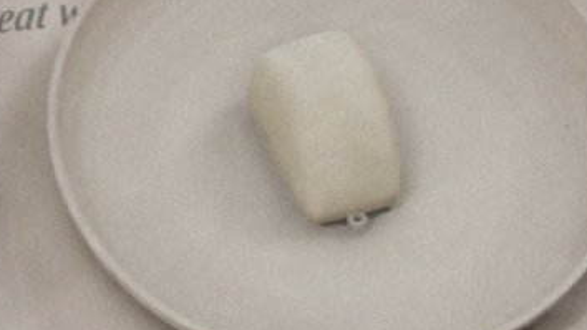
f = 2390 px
From the viewpoint of this photo, the white plate at (156, 116) is 83.2 centimetres away.
The photo places the white rounded block at (342, 165) at a depth of 79.2 centimetres.
The camera is separated from point (304, 148) by 78.9 centimetres.
The range from the camera to point (431, 131) is 83.6 centimetres.
The estimated depth of point (272, 48) from the camera is 85.2 centimetres.
